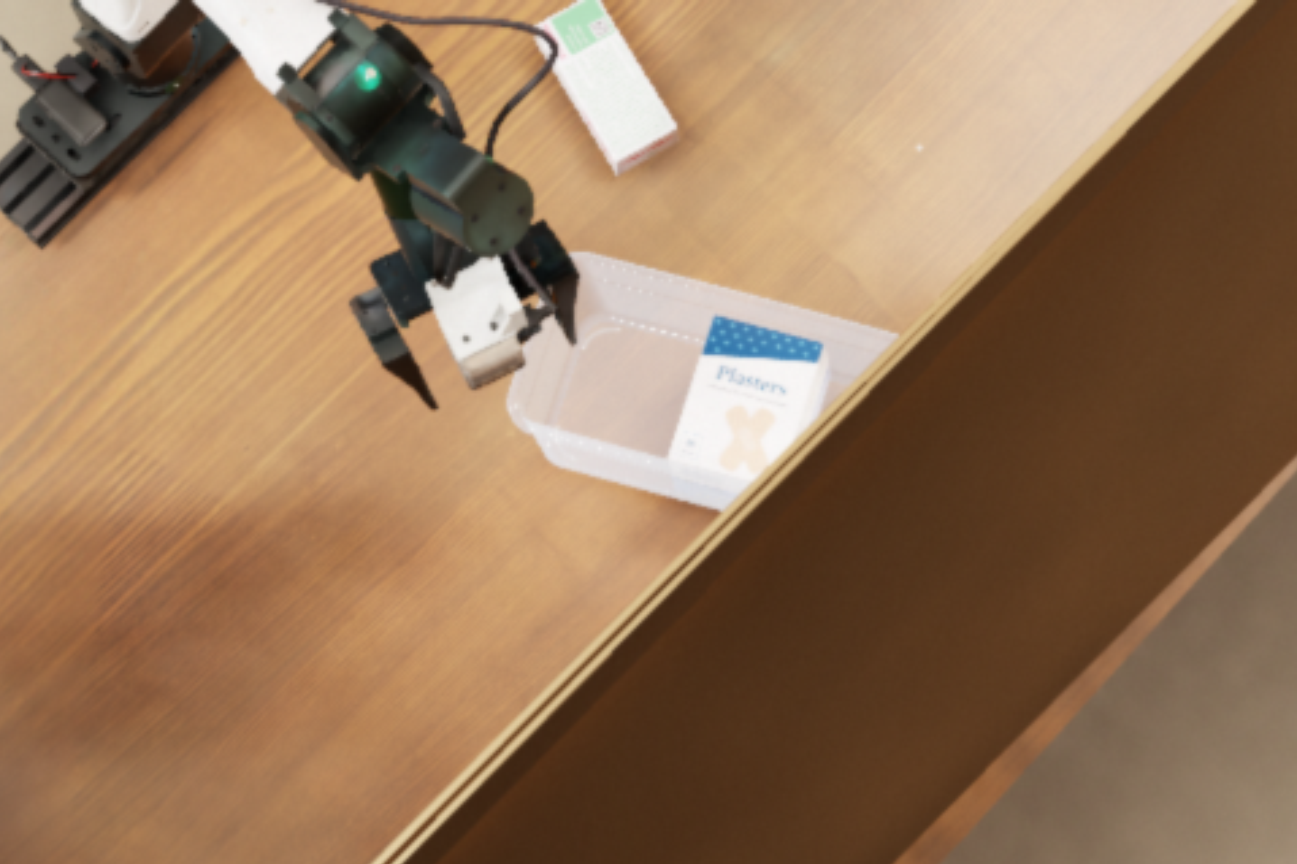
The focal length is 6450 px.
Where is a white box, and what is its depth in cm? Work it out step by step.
Location: (594, 50)
Endpoints: (561, 10), (650, 156)
Size in pixels = √((650 − 561)² + (156 − 10)²) = 171 px
True size ≈ 12.1 cm
Depth = focal length × true size ÷ size in pixels = 6450 × 12.1 ÷ 171 = 456.4 cm
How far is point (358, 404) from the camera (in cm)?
443.7
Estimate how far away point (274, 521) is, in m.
4.415
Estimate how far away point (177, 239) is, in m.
4.477
